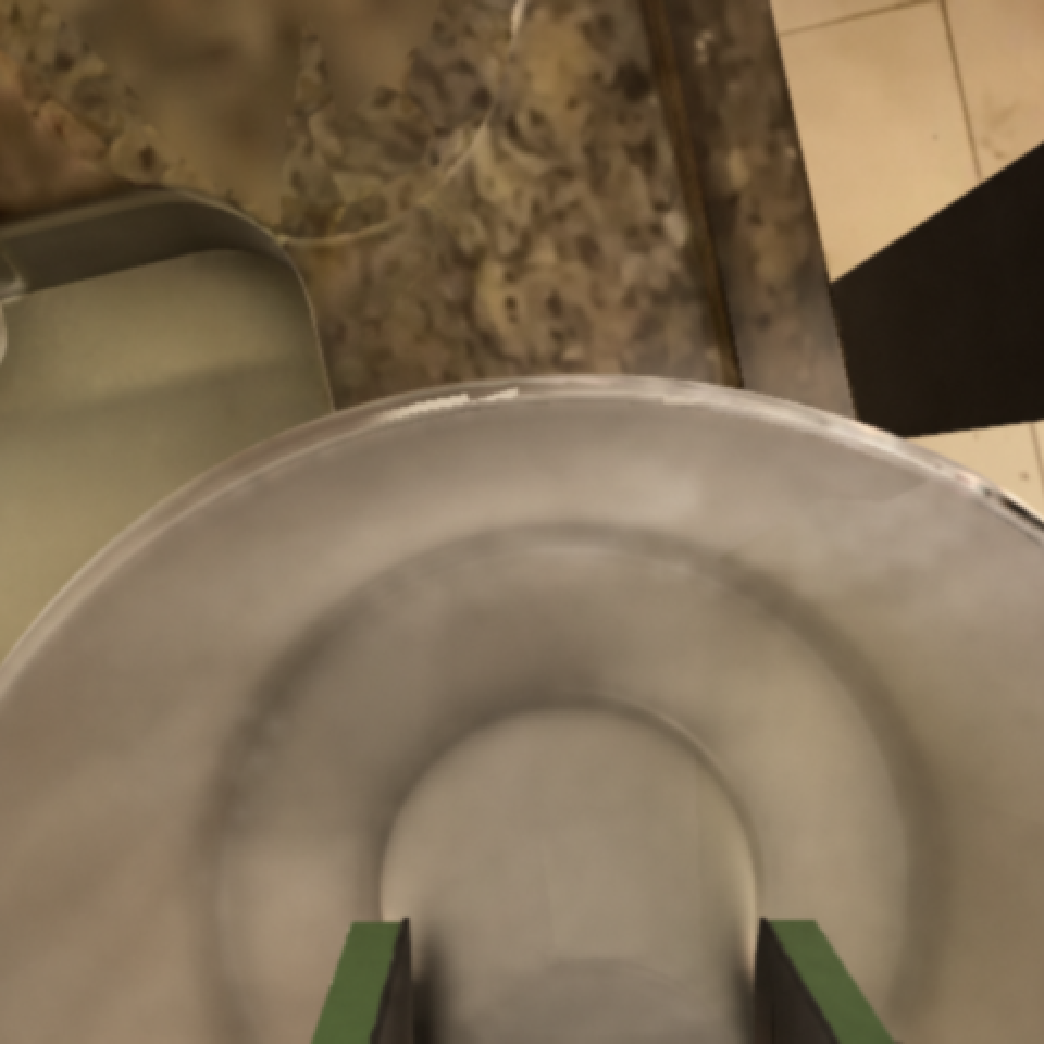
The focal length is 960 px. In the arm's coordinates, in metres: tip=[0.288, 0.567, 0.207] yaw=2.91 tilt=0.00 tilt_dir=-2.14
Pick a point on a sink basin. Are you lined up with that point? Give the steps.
Sink basin: pixel (35, 251)
Where the gripper would land: (552, 736)
Gap right in the picture ≈ -0.207 m
Gap up in the picture ≈ 0.171 m
Picture right, in the arm's axes = (cos(yaw), sin(yaw)) = (cos(2.91), sin(2.91)) = (-0.973, 0.230)
Picture up, in the arm's axes = (-sin(yaw), cos(yaw)) = (-0.230, -0.973)
Move = gap right · picture right + gap up · picture up = -0.207 · (-0.973, 0.230) + 0.171 · (-0.230, -0.973) = (0.162, -0.214) m
Goal = tip + move = (0.288, 0.567) + (0.162, -0.214) = (0.450, 0.353) m
Distance to move = √(0.162² + (-0.214)²) = 0.268 m
Lined up (within 0.02 m)? 0.268 ≥ 0.02, so no
